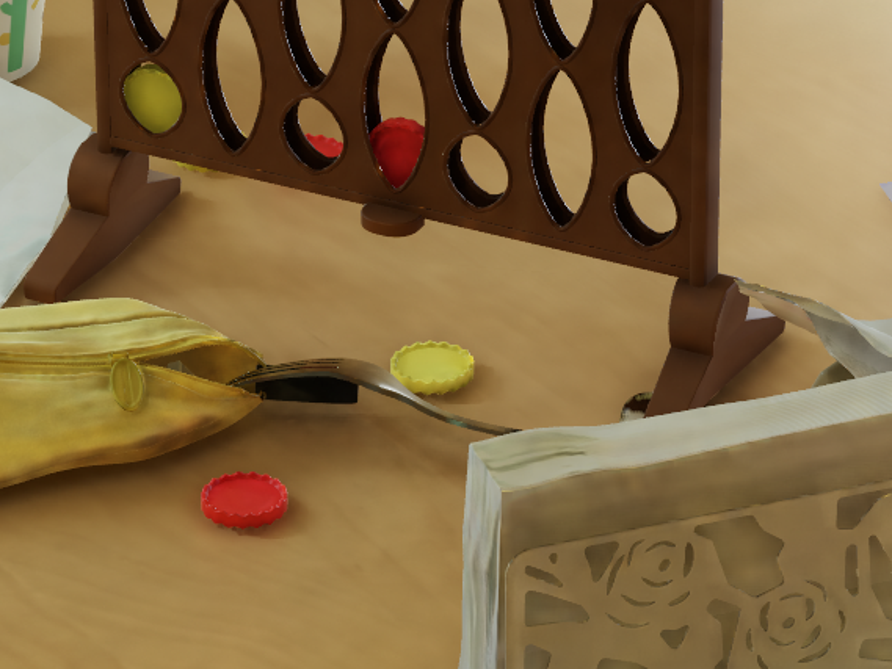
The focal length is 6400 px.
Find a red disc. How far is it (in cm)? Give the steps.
Pixel: (251, 489)
Endpoints: (200, 500), (286, 500)
Apparent size = 286 - 200 = 86 px
True size ≈ 3.2 cm
Depth = focal length * true size / apparent size = 6400 * 3.2 / 86 = 238.1 cm
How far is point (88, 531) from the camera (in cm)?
233.5
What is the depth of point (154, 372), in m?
2.377
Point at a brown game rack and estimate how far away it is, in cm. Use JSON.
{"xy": [706, 343], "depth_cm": 239.9}
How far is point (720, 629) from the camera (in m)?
2.086
